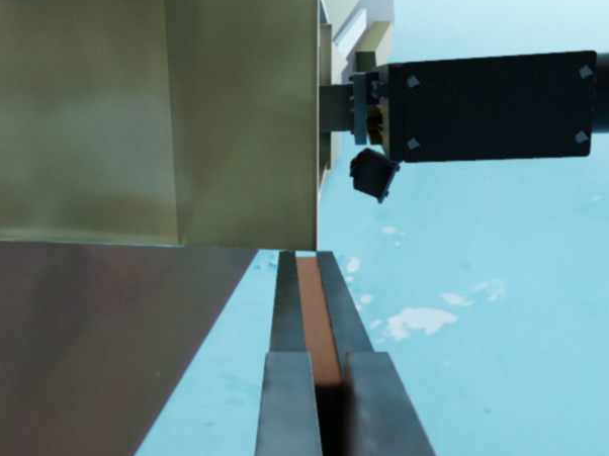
> How far does the TCP still need to travel forward to reach the level of the brown cardboard box at (x=18, y=83)?
A. 57 mm
B. 34 mm
A.
> Current distance from fingertips to point (x=2, y=67)?
A. 194 mm
B. 121 mm
C. 75 mm
B.
> How much further along its pointing direction must the tool tip go to reach the level of point (x=368, y=173)?
A. 416 mm
B. 652 mm
C. 169 mm
D. 265 mm
C.
